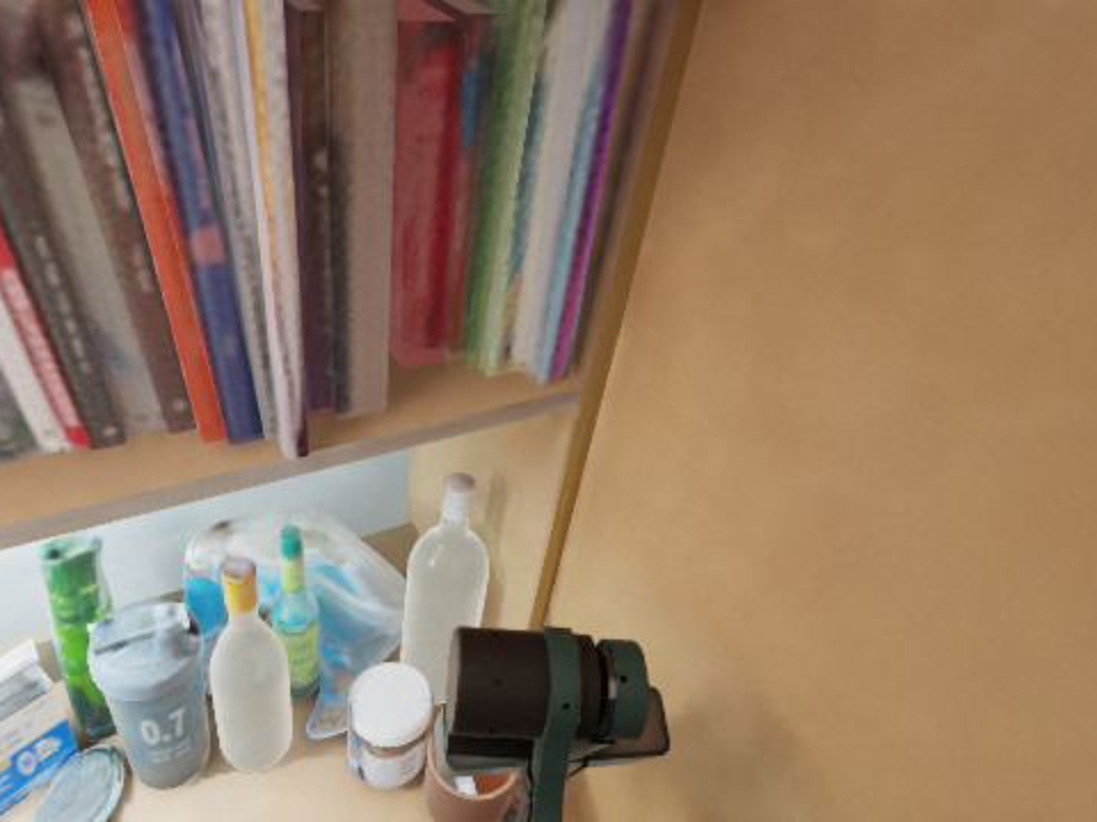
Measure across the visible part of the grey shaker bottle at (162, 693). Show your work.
Real size ≈ 8.8 cm
Opposite edges: (105, 698), (205, 690)
Apparent size = √((205 - 105)² + (698 - 690)²) = 100 px
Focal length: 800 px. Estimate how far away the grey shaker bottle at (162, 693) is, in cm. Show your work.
Depth = focal length × real size / apparent size = 800 × 8.8 / 100 = 70.4 cm
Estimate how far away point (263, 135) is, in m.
0.387
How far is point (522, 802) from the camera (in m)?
0.421
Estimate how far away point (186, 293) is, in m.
0.453
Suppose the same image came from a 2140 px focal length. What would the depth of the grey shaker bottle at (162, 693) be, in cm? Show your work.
Depth = focal length × real size / apparent size = 2140 × 8.8 / 100 = 188.3 cm
